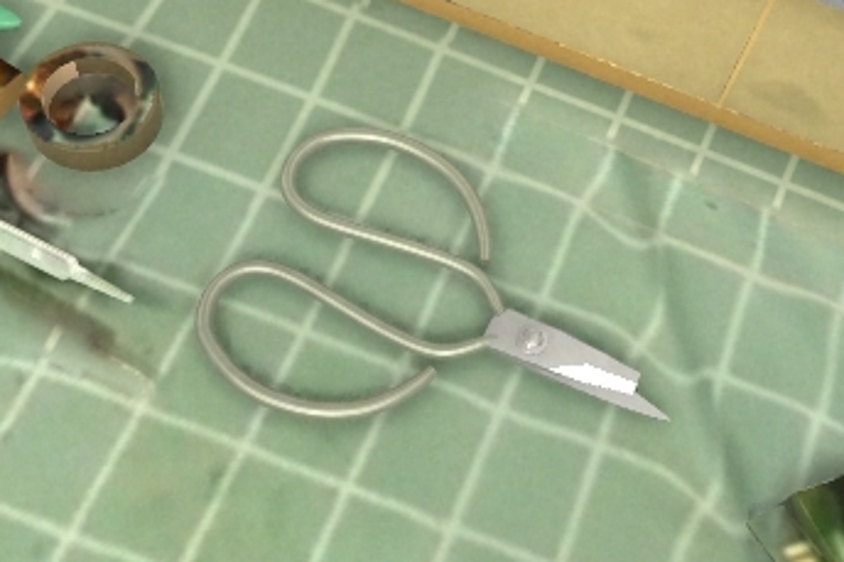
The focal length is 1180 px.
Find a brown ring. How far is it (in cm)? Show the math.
Pixel: (94, 116)
Edge pixels: (27, 128), (159, 84)
Size in pixels = √((159 - 27)² + (128 - 84)²) = 139 px
True size ≈ 5.7 cm
Depth = focal length · true size / size in pixels = 1180 · 5.7 / 139 = 48.4 cm
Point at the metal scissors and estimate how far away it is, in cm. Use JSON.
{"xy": [504, 339], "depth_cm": 48.8}
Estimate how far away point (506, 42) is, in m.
0.577
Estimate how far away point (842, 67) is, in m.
0.509
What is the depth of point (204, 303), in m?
0.480
